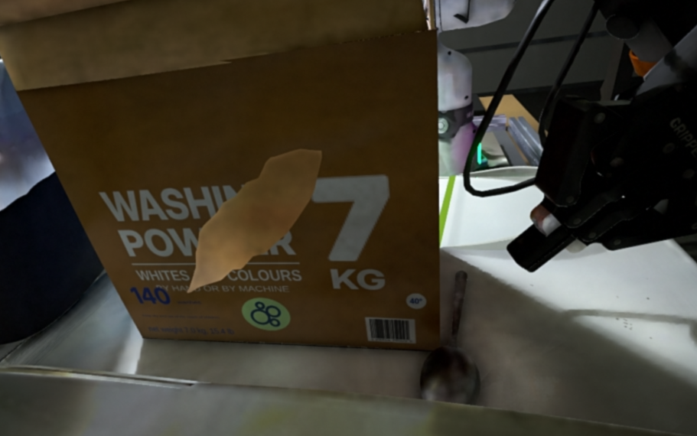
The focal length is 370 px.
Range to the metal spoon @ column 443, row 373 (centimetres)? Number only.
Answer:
27.2
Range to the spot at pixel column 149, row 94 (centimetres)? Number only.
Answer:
24.3
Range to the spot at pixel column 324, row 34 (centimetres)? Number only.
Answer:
21.1
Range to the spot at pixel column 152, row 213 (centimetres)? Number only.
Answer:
28.8
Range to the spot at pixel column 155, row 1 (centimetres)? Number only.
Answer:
21.9
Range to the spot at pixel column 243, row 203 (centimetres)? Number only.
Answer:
27.2
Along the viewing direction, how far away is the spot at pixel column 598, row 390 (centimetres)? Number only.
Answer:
26.6
